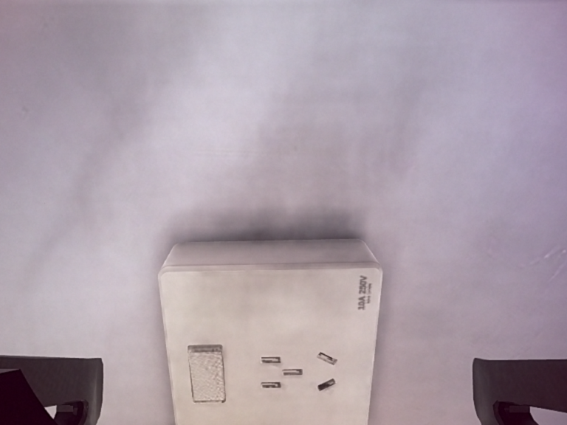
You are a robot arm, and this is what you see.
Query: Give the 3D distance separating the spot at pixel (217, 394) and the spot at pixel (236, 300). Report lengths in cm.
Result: 4.6
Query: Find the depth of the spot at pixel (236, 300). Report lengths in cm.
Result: 12.7
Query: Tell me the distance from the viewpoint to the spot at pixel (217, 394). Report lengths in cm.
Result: 13.9
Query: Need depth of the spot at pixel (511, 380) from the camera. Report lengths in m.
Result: 0.075
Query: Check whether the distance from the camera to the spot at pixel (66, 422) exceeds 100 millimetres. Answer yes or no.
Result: No.
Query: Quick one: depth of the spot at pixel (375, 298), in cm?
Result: 13.1
